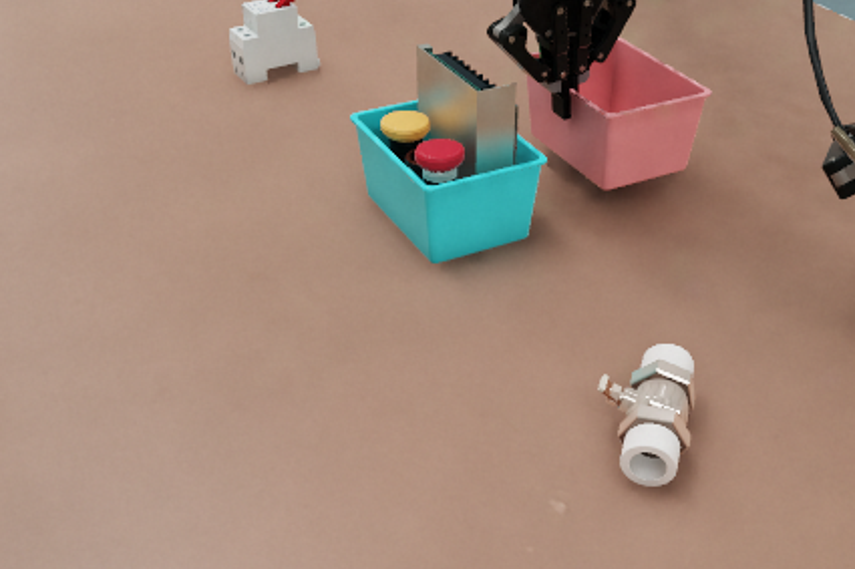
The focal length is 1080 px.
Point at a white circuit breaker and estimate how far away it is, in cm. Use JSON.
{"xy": [292, 43], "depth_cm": 112.0}
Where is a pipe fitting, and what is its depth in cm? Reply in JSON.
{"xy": [664, 419], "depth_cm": 65.2}
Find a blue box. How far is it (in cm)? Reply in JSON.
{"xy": [495, 196], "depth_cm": 84.1}
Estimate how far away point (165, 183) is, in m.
0.943
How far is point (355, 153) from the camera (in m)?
1.001
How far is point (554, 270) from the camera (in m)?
0.852
